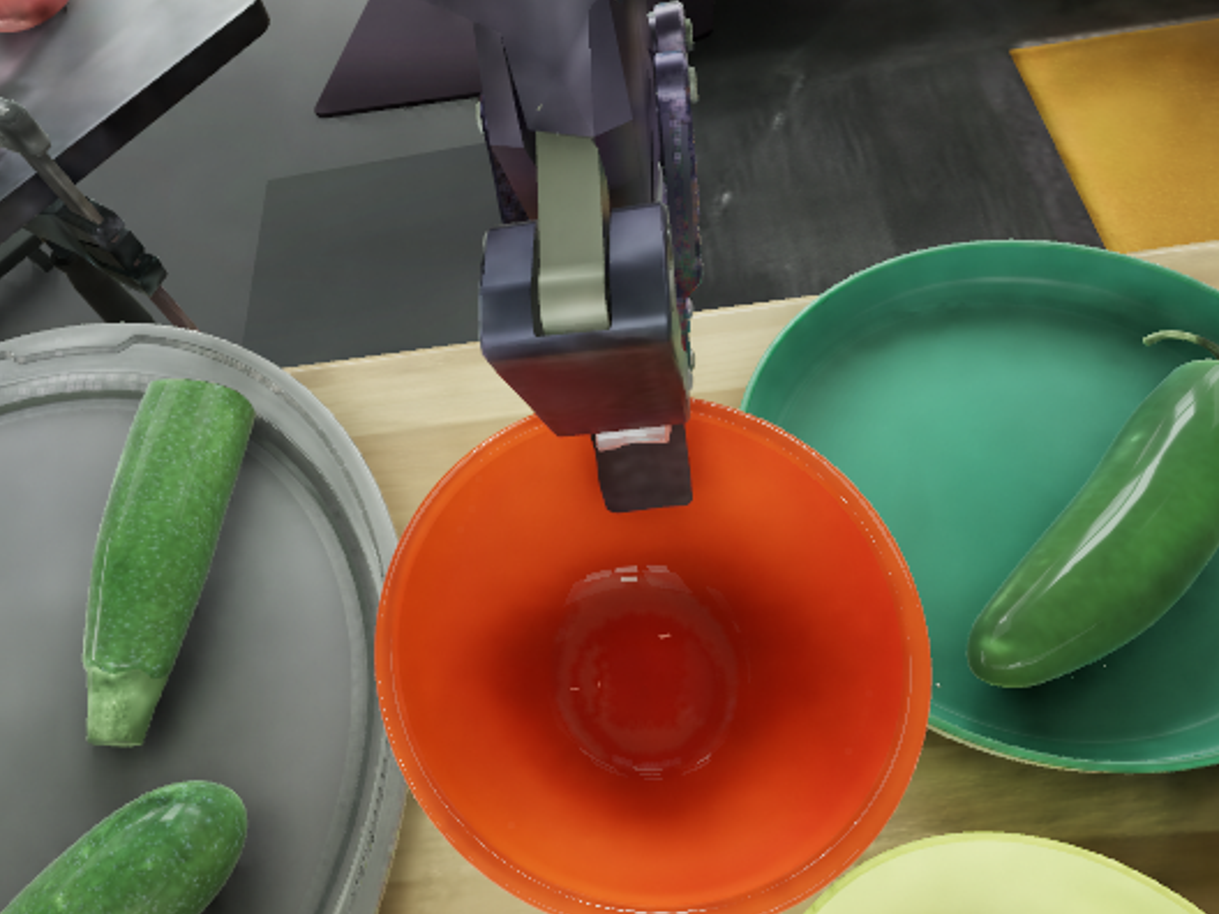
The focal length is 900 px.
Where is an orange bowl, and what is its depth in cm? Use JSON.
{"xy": [772, 709], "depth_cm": 21.1}
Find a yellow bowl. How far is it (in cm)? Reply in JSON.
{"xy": [1021, 880], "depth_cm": 21.6}
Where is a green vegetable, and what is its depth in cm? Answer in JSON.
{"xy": [1125, 552], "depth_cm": 24.5}
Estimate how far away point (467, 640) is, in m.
0.216
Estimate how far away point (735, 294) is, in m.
1.321
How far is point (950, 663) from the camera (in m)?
0.271
